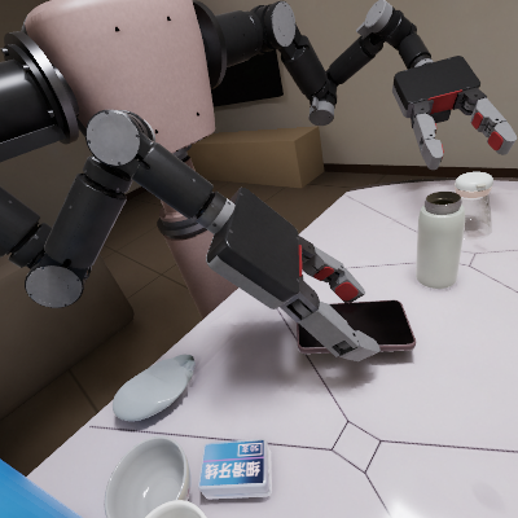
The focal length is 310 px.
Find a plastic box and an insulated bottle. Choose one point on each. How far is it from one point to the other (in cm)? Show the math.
Plastic box: at (224, 470), depth ~ 37.4 cm
Insulated bottle: at (446, 231), depth ~ 49.1 cm
Difference across the image ~ 44.9 cm
Depth difference = 49.1 - 37.4 = 11.7 cm
Straight-line distance = sqrt(difference across the image**2 + depth difference**2) = sqrt(44.9**2 + 11.7**2) = 46.4 cm
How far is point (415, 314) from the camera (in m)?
0.528
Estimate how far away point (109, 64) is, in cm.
50.2
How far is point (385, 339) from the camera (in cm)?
45.4
